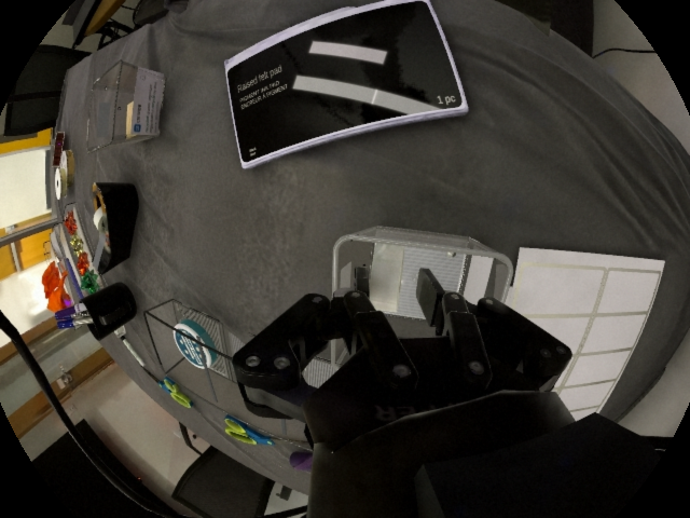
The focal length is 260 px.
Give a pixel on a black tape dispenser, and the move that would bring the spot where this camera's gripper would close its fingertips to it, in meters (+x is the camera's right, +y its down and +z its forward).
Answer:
(111, 247), offset (-0.386, -0.033, 0.105)

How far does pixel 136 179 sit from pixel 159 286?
16.8 centimetres

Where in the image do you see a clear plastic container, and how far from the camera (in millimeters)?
(137, 96), 182 millimeters

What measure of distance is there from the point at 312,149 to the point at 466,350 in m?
0.189

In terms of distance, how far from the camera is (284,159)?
0.674ft

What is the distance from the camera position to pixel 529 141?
152 millimetres

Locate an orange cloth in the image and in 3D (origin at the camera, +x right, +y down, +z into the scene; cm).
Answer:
(57, 300), at (-73.2, 10.6, 35.1)

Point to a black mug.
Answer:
[105,309]

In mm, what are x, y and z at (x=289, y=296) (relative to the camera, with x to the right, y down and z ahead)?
(-57, 38, 258)

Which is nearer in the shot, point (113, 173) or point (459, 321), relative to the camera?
point (459, 321)

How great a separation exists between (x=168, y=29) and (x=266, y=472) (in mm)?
898

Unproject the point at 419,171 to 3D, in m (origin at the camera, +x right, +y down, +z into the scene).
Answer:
(0.059, -0.069, 0.188)

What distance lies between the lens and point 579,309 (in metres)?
0.172

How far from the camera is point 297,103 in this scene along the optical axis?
17.7cm

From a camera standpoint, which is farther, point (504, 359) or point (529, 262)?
point (529, 262)

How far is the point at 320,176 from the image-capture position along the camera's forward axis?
20.6 cm

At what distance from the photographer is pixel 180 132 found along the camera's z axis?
231mm

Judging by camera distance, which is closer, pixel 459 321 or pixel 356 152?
pixel 459 321

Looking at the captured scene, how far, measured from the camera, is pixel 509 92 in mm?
143

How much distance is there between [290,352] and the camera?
8.4 cm

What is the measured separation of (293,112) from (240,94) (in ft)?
0.201
